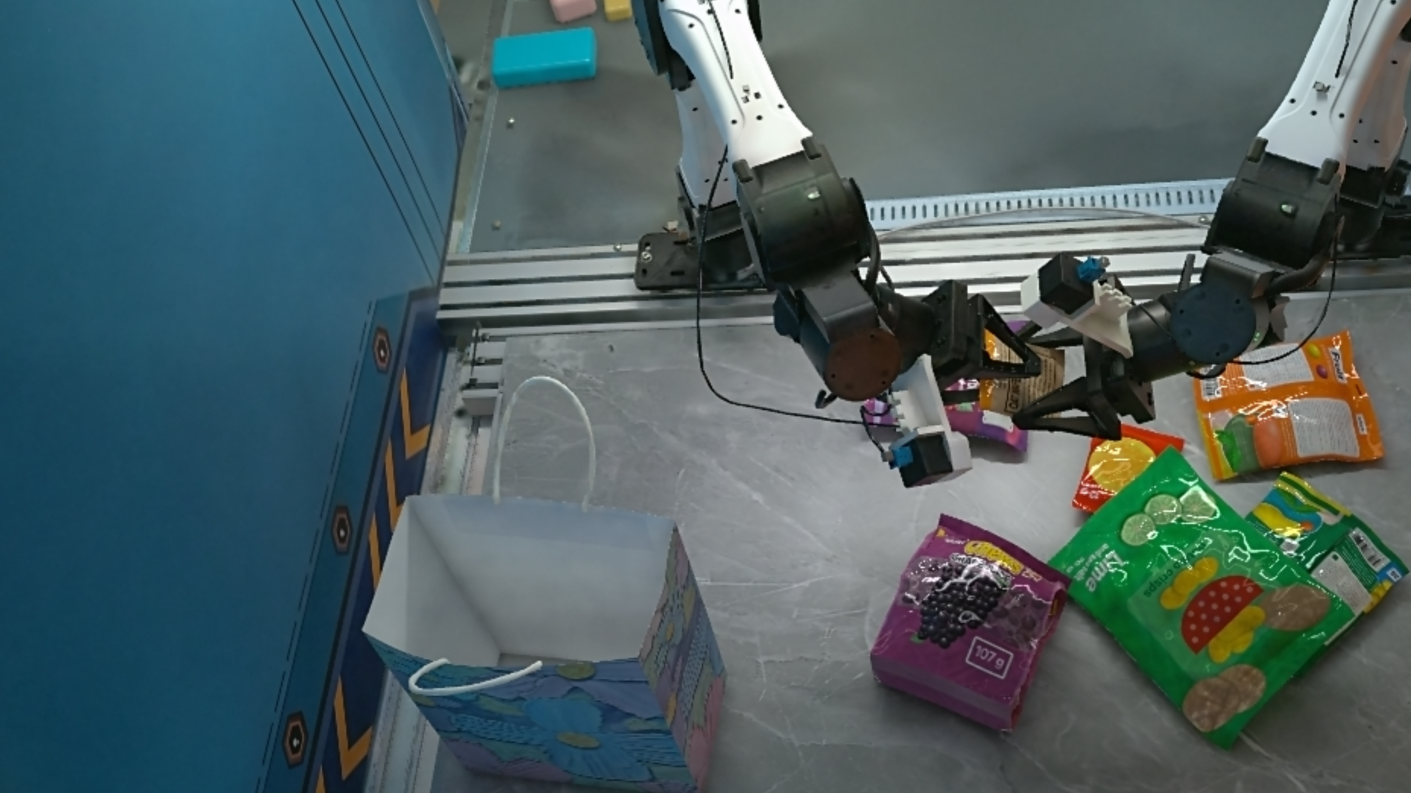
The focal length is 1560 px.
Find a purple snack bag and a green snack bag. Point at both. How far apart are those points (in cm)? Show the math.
Purple snack bag: pixel (998, 611), depth ~ 130.1 cm
Green snack bag: pixel (1168, 600), depth ~ 130.6 cm
Offset in the image plane ~ 14.3 cm
Depth offset = 130.6 - 130.1 = 0.5 cm
Straight-line distance = sqrt(offset in the image plane**2 + depth offset**2) = sqrt(14.3**2 + 0.5**2) = 14.3 cm
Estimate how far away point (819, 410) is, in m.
1.509
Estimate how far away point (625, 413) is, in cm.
153.3
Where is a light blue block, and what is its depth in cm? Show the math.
Pixel: (577, 46)
Opposite edges: (492, 63), (596, 51)
Size in pixels = sqrt((596 - 492)**2 + (63 - 51)**2) = 105 px
Real size ~ 12.1 cm
Depth = focal length * real size / size in pixels = 1560 * 12.1 / 105 = 179.8 cm
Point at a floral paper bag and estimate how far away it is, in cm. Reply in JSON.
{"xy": [556, 634], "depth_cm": 134.9}
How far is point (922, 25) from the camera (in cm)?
178.9
